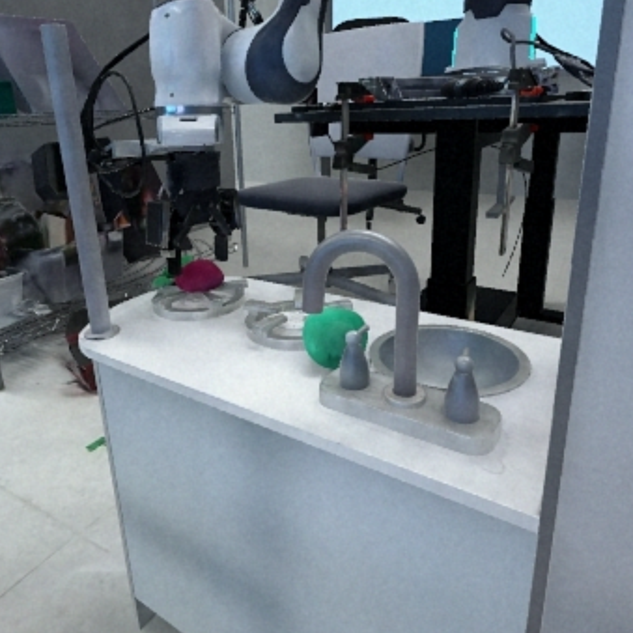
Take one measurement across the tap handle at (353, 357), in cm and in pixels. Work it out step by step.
Actual size: about 5.4 cm
Endpoints: (353, 330), (353, 389)
Apparent size = 389 - 330 = 59 px
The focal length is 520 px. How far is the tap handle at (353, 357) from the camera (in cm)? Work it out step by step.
Depth = focal length * actual size / apparent size = 520 * 5.4 / 59 = 47.6 cm
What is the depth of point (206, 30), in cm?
62.7
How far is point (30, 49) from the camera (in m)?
1.457
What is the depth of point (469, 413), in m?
0.415
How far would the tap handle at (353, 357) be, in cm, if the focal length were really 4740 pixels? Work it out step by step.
Depth = focal length * actual size / apparent size = 4740 * 5.4 / 59 = 433.8 cm
